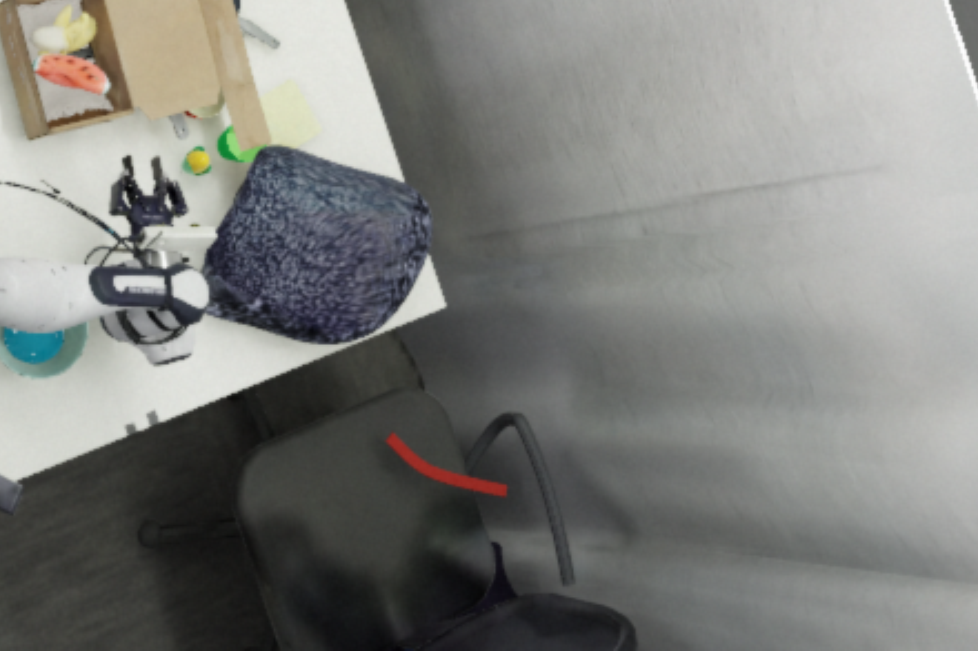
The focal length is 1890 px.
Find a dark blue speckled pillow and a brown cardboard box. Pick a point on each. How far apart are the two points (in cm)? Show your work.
Dark blue speckled pillow: at (314, 236), depth ≈ 324.9 cm
Brown cardboard box: at (187, 58), depth ≈ 324.5 cm
Difference across the image ≈ 37.6 cm
Depth difference = 324.9 - 324.5 = 0.4 cm
Total distance = √(difference across the image² + depth difference²) = √(37.6² + 0.4²) = 37.6 cm
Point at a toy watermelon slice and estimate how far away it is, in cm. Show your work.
Position in the image: (58, 72)
Opposite edges: (33, 62), (108, 81)
Size in the image = √((108 - 33)² + (81 - 62)²) = 77 px
Physical size ≈ 12.9 cm
Depth = focal length × physical size / size in the image = 1890 × 12.9 / 77 = 316.6 cm
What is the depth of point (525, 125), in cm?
358.7
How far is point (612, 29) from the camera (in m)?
3.267
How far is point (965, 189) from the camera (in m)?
2.664
